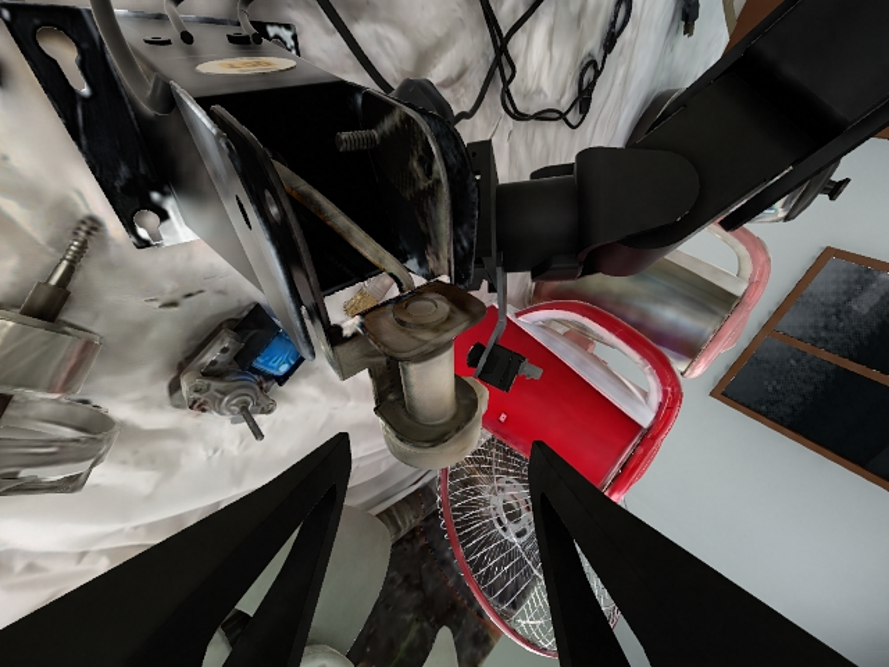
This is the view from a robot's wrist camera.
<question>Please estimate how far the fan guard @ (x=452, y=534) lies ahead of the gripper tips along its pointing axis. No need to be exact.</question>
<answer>8 inches.</answer>
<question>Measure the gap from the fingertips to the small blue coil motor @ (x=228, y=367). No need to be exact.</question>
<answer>7 inches.</answer>
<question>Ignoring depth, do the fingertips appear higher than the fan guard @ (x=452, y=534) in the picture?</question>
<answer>Yes.</answer>
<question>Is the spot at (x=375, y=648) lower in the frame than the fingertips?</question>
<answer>Yes.</answer>
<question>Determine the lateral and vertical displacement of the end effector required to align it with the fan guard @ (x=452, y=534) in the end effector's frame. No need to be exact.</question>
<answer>Right by 0 inches / down by 14 inches.</answer>
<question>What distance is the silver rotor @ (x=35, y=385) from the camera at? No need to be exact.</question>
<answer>5 inches.</answer>
